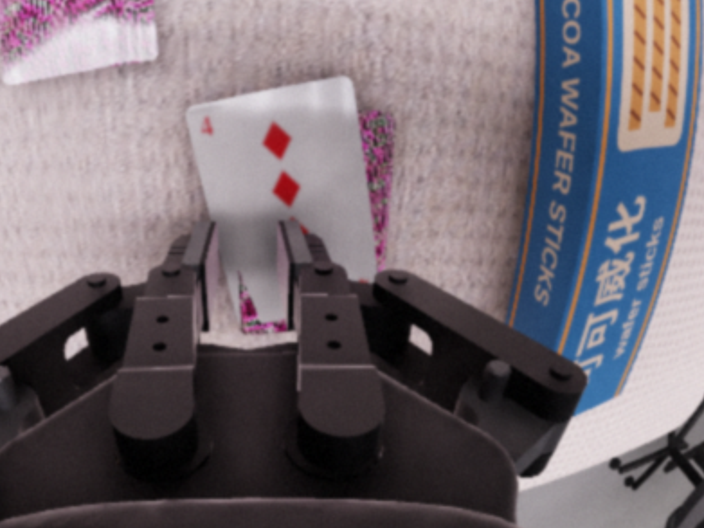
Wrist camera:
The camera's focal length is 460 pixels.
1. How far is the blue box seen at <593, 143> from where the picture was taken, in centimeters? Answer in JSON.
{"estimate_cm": 13.8}
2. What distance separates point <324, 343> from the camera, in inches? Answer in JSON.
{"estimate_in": 3.1}
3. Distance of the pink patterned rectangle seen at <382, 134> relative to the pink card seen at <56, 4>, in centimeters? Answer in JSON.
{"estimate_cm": 12.3}
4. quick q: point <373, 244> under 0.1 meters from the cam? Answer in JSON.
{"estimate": false}
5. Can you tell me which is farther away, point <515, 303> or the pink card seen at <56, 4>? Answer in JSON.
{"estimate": "point <515, 303>"}
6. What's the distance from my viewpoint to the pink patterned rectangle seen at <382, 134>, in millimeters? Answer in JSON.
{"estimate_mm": 157}
